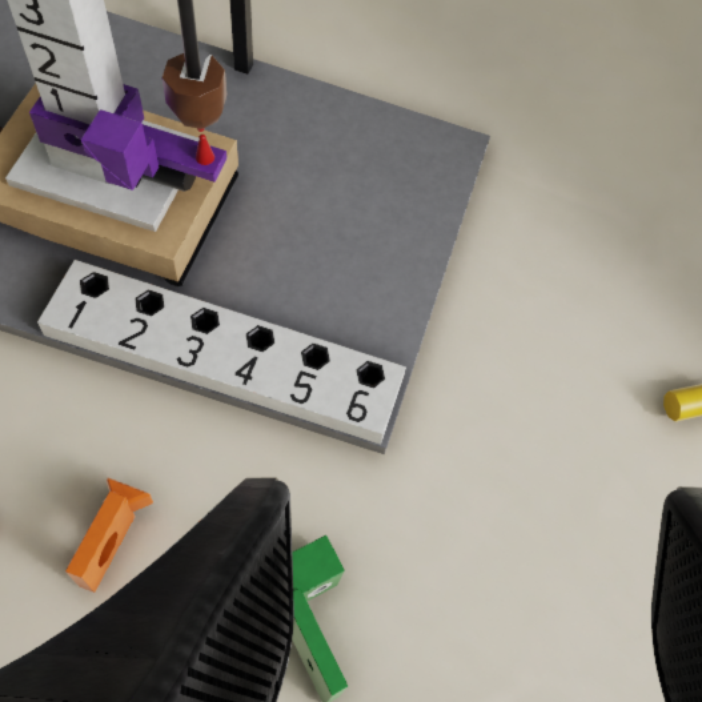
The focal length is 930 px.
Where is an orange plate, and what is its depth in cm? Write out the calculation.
Position in the image: (99, 548)
Opposite edges: (85, 589), (131, 486)
Size in pixels = √((131 − 85)² + (589 − 486)²) = 113 px
Physical size ≈ 4.3 cm
Depth = focal length × physical size / size in pixels = 930 × 4.3 / 113 = 35.4 cm
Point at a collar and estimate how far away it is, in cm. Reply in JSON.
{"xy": [120, 133], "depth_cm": 36.5}
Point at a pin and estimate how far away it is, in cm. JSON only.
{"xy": [694, 401], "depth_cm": 44.5}
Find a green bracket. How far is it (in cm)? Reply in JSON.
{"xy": [315, 576], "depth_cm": 36.9}
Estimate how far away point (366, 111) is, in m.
0.51
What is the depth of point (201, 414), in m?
0.42
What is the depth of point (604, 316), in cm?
47.9
